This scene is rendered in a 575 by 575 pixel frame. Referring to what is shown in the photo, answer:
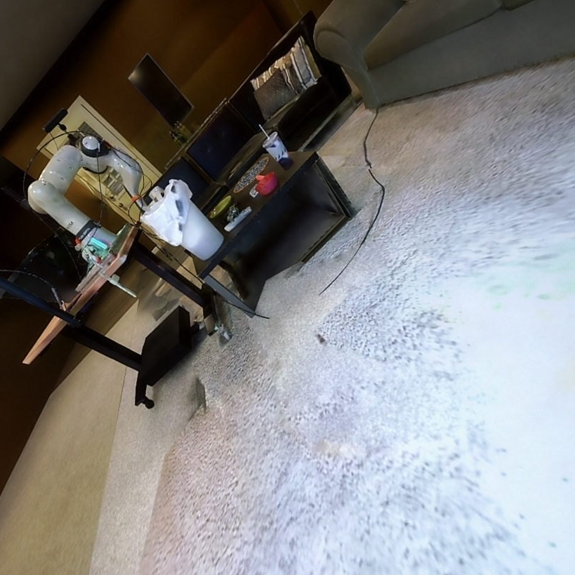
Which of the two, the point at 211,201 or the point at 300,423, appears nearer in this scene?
the point at 300,423

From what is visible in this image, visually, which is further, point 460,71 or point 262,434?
point 460,71

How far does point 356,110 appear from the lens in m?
2.428

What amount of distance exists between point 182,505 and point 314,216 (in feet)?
5.206

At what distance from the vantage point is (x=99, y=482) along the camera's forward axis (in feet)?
4.751

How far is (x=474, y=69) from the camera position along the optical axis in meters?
1.432

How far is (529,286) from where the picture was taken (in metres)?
0.782

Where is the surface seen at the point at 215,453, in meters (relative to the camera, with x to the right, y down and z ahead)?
(-0.301, 0.670, 1.065)

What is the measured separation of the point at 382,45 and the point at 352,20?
300mm

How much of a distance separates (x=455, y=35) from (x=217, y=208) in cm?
144.8

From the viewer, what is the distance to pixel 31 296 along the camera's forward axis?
1.045m

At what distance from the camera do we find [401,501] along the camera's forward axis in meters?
0.650

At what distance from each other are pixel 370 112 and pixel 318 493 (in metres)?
2.431

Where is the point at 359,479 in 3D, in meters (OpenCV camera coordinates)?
(0.177, 0.499, 0.723)

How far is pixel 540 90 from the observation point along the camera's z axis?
1213 millimetres

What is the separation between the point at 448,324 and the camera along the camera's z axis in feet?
2.763
